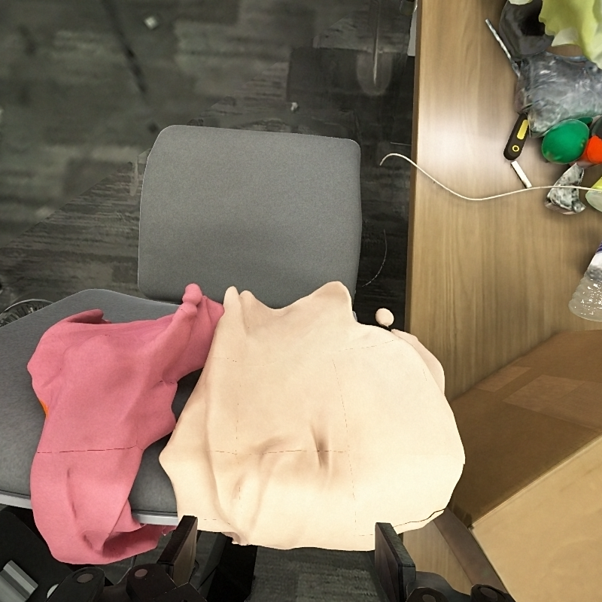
- How far across, left or right, is the short slotted bar at pixel column 6, row 582 from the jaws? Round it. Use a full sentence.
- The off-center distance of the short slotted bar at pixel column 6, row 582 from the gripper centerline is 27 centimeters left.
- Am I, at my fingertips, closer than 24 centimeters to point column 176, row 406? (Y/N)
- Y
- From the wrist cam's point of view, where is point column 104, row 321 relative to the gripper's aim, horizontally and vertically? Round it. Use a full sentence.
- To line the gripper up with point column 104, row 321, it should move 19 centimeters left and 12 centimeters up.
- Along the direction of approach, how far does the short slotted bar at pixel column 6, row 582 lie ahead of the tips? Round it. Use a full sentence.
- Moving straight along its axis, the tool tip reaches the level of the short slotted bar at pixel column 6, row 582 after 18 centimeters.
- Does the TCP fall short of point column 104, row 321 after 10 centimeters along its heading? (Y/N)
- Y
- Teleop check: in the wrist view, should I jog up or down to line up with the short slotted bar at pixel column 6, row 582, and how far? Round it. Use a full sentence.
- In the end effector frame, the vertical misalignment between the approach axis and the short slotted bar at pixel column 6, row 582 is 14 centimeters down.
